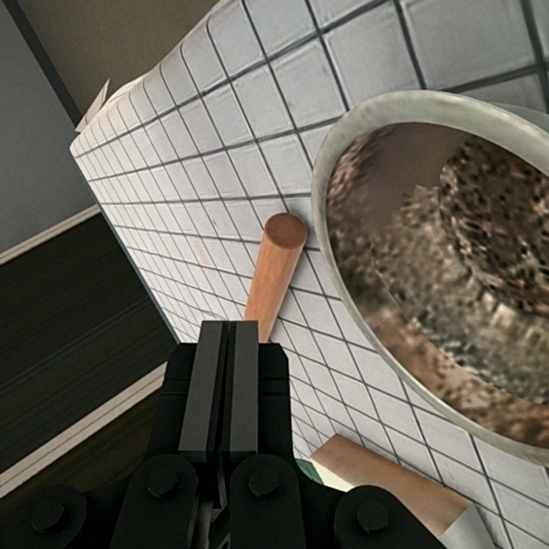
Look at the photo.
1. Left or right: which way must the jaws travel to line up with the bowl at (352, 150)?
The side of the gripper that the bowl at (352, 150) is on is the right.
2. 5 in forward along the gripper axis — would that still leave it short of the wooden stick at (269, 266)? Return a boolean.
true
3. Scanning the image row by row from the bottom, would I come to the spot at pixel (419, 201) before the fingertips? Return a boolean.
False.
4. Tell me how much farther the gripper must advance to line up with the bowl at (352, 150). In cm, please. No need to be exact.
The forward distance from the fingertips along the tool axis to the bowl at (352, 150) is 8 cm.
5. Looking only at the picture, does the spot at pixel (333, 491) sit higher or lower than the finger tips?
The spot at pixel (333, 491) is lower in the picture.
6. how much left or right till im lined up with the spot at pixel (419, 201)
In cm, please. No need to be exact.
I need to move sideways to line up with the spot at pixel (419, 201), and the move is 7 cm right.
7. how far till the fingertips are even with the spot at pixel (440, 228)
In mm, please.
In the gripper's forward direction, the gap from the tips to the spot at pixel (440, 228) measures 97 mm.
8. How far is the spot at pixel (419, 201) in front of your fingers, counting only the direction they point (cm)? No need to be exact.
Counting only the direction the gripper points, the spot at pixel (419, 201) is ahead of the jaw tips by 10 cm.
